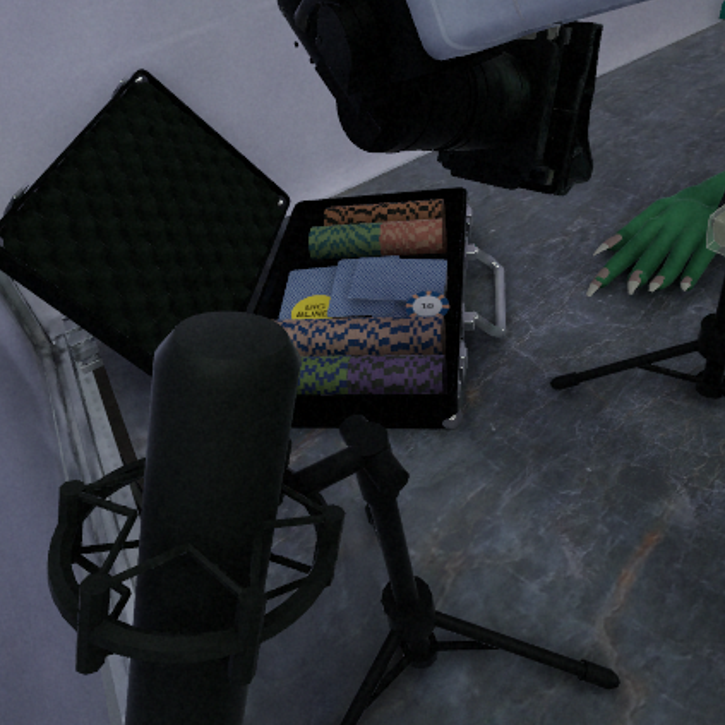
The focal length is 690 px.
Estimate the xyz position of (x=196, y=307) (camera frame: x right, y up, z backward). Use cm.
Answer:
(-15.1, 5.0, -61.4)

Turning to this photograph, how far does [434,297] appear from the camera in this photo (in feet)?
2.08

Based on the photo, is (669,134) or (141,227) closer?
(141,227)

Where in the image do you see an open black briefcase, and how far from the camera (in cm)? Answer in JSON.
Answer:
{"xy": [125, 225], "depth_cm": 59.0}

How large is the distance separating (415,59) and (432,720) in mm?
357

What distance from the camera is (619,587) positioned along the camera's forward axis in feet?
1.50

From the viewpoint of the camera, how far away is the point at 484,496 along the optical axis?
0.52 meters

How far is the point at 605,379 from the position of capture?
1.876ft

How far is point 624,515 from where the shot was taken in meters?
0.49

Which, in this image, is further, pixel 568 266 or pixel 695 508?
pixel 568 266

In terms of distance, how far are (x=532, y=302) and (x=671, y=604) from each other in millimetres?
288

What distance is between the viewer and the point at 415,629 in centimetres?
38.8

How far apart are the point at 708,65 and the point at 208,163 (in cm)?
67.9

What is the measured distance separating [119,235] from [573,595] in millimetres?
441

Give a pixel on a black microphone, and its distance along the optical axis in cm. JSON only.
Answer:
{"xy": [175, 691], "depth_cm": 24.0}

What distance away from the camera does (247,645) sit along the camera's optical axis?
0.20 meters

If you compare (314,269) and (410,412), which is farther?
(314,269)

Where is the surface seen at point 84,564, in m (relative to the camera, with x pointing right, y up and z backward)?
(-0.095, -0.068, -0.238)

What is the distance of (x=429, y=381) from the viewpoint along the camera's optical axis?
54.7cm
